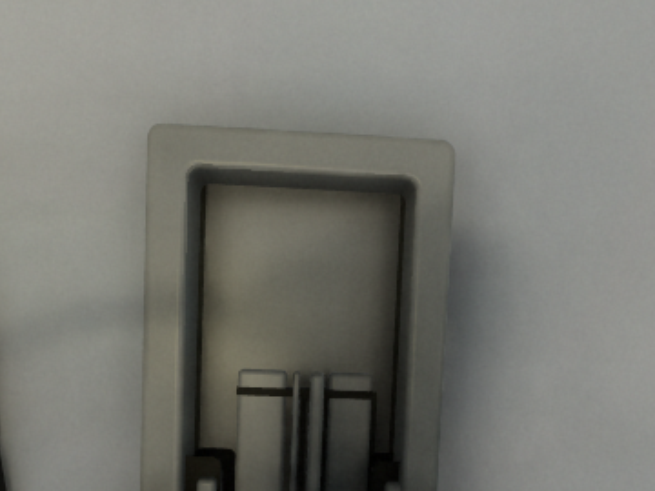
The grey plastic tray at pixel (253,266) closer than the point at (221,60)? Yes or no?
yes

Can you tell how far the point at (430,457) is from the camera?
Maybe 7.1 centimetres.

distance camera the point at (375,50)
About 12.0 centimetres.

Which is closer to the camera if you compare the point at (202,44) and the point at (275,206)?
The point at (275,206).

